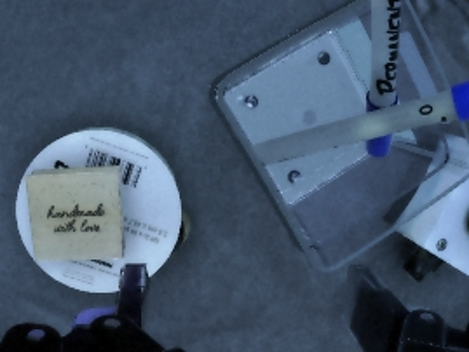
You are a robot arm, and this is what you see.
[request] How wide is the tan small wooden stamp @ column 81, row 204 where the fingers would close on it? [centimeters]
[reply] 5.2 centimeters
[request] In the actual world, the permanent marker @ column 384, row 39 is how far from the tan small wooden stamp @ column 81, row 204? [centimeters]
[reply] 17.2 centimeters
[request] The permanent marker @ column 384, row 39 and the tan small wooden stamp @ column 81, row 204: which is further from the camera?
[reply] the tan small wooden stamp
